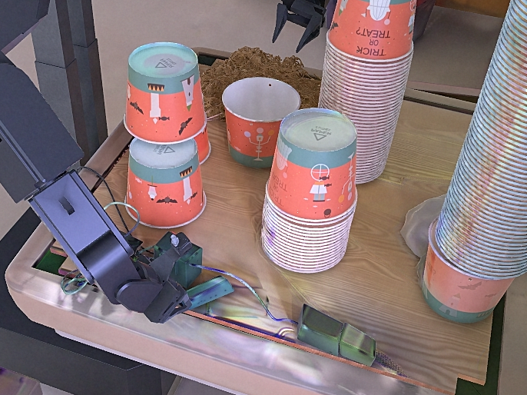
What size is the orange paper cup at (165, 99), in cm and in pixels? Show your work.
Physical span: about 20.0 cm
Endpoints: (165, 42), (165, 144)
Apparent span = 144 - 42 = 102 px
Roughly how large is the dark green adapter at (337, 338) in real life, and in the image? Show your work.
Physical span: about 13.9 cm
Endpoints: (298, 320), (375, 355)
Apparent span = sqrt((375 - 298)^2 + (355 - 320)^2) = 85 px
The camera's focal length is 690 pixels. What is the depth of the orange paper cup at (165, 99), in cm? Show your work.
Distance from the camera = focal length * physical span / apparent span = 690 * 20.0 / 102 = 135.3 cm
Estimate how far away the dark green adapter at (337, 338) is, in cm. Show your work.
Distance from the camera = focal length * physical span / apparent span = 690 * 13.9 / 85 = 112.8 cm
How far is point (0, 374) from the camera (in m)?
1.469
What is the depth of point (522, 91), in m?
0.888
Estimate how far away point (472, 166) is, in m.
1.004
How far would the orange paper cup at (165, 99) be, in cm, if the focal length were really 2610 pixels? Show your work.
Distance from the camera = focal length * physical span / apparent span = 2610 * 20.0 / 102 = 511.8 cm
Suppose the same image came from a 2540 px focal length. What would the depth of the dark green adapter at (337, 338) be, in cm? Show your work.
Distance from the camera = focal length * physical span / apparent span = 2540 * 13.9 / 85 = 415.4 cm
